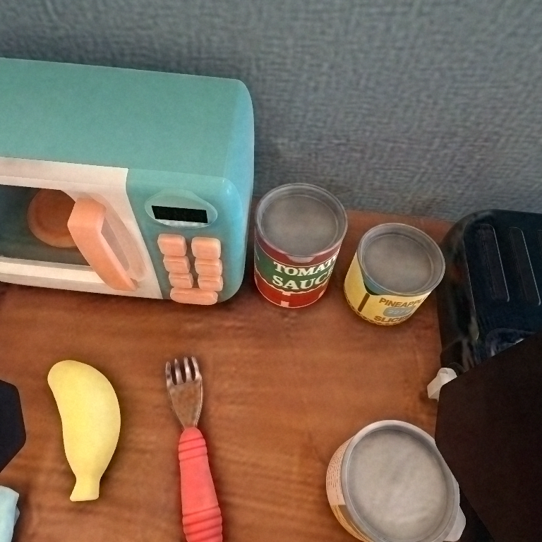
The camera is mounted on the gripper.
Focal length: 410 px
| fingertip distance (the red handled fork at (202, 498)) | 22.1 centimeters |
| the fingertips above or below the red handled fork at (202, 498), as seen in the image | above |
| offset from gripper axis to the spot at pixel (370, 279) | 7.9 centimeters right, 3.7 centimeters down |
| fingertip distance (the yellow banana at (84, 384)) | 24.2 centimeters |
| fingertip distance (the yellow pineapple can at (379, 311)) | 26.2 centimeters |
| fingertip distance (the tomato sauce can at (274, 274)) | 23.0 centimeters |
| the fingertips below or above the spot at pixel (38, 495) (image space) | above |
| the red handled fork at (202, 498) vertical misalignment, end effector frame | 16.0 centimeters down |
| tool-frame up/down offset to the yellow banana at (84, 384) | 10.1 centimeters down |
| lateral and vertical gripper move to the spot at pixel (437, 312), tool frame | 14.7 centimeters right, 7.6 centimeters down |
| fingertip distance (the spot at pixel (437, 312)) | 30.8 centimeters |
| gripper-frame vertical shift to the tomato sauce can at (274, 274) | 3.5 centimeters down |
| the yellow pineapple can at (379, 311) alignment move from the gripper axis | 9.2 centimeters right, 6.7 centimeters down |
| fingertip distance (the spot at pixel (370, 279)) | 23.6 centimeters |
